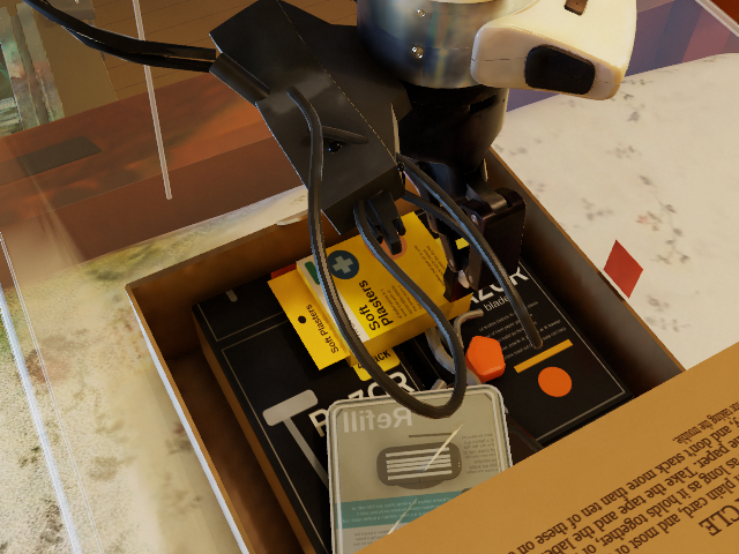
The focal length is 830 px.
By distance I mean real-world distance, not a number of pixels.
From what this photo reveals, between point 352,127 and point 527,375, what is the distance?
9.71 inches

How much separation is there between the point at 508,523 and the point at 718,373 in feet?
0.393

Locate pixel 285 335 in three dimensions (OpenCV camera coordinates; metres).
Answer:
(-0.056, 0.039, 0.554)

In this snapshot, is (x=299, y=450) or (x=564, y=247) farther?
(x=564, y=247)

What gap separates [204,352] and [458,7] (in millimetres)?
341

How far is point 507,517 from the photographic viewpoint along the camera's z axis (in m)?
0.321

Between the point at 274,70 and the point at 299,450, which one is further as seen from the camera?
the point at 299,450

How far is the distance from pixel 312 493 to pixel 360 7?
10.84 inches

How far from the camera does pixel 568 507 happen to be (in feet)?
1.052

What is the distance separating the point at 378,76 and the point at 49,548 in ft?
1.231

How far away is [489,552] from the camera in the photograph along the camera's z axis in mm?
310

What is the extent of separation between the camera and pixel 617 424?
1.143ft

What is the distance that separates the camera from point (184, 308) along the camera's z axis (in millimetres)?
575

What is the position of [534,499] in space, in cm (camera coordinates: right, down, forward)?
(6.4, 8.7, 32.6)

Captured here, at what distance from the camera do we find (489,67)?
1.215ft

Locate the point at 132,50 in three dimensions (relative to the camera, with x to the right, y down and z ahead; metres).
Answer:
(-0.105, -0.100, 0.369)

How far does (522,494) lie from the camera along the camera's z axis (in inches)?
12.91

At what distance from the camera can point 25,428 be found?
0.587 metres

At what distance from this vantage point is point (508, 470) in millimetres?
338

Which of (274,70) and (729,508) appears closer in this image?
(729,508)

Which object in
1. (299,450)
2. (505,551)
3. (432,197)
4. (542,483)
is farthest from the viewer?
(299,450)

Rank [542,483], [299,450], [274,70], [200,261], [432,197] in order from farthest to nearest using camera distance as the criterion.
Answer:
[200,261] → [299,450] → [432,197] → [274,70] → [542,483]

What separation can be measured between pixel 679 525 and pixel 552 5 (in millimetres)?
222
